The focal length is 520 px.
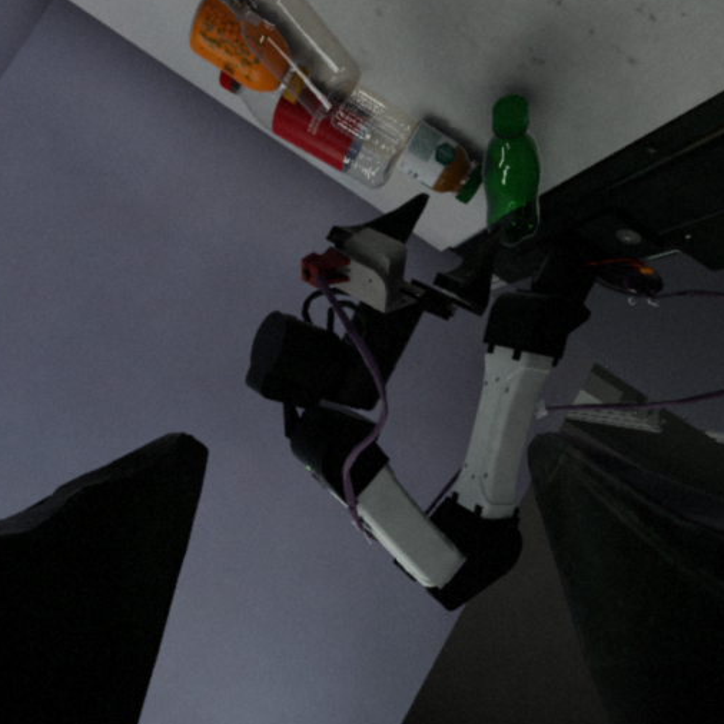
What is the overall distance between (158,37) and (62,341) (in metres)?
0.448

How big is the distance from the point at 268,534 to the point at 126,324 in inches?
15.87

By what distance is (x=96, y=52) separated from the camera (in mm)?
803

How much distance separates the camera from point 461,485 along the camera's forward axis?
2.053ft

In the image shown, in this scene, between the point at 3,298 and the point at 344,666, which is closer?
the point at 3,298

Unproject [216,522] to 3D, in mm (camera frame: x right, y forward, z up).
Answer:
(-233, 831, -260)

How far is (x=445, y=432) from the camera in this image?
91.2 centimetres

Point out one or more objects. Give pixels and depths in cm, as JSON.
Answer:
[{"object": "clear plastic bottle", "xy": [361, 116], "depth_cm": 55.0}, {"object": "green plastic bottle", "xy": [517, 185], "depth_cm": 50.0}]

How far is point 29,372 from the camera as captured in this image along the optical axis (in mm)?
778

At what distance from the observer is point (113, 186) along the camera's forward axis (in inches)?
31.70

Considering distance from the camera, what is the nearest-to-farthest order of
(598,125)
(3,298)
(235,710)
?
(598,125) → (3,298) → (235,710)

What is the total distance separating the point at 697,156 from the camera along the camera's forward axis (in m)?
0.426

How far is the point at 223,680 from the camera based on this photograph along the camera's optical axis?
32.69 inches

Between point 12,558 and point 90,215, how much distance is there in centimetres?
85.1

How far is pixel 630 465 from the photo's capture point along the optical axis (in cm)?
10.7

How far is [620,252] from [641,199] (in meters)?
0.088

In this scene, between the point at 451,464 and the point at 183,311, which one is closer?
the point at 183,311

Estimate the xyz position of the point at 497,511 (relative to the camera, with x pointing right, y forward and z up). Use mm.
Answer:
(155, 600, -172)
